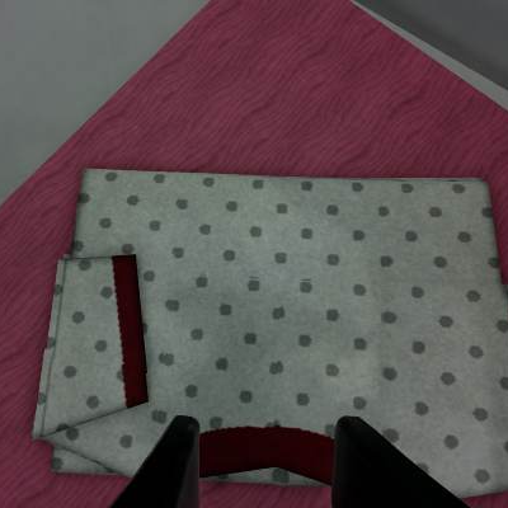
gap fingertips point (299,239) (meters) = 0.212
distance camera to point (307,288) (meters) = 0.289
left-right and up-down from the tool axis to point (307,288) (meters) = right 0.051, then down 0.022
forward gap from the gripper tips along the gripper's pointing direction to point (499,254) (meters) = 0.205
